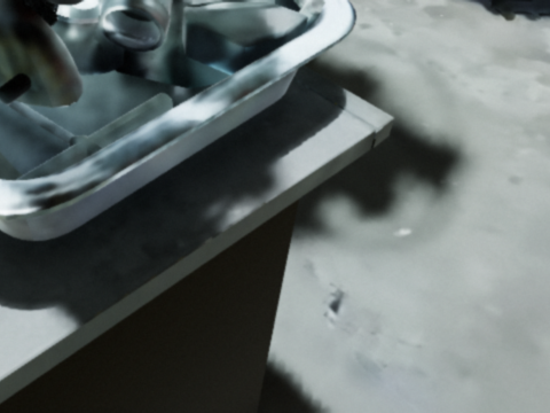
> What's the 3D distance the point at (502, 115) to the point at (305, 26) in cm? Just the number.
63
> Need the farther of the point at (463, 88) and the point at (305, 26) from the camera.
point at (463, 88)
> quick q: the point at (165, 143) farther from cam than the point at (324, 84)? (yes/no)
No.
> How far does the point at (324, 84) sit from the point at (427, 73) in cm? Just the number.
61
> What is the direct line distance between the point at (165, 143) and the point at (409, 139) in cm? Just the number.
62
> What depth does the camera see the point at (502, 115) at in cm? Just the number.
87
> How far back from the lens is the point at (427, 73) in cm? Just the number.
91
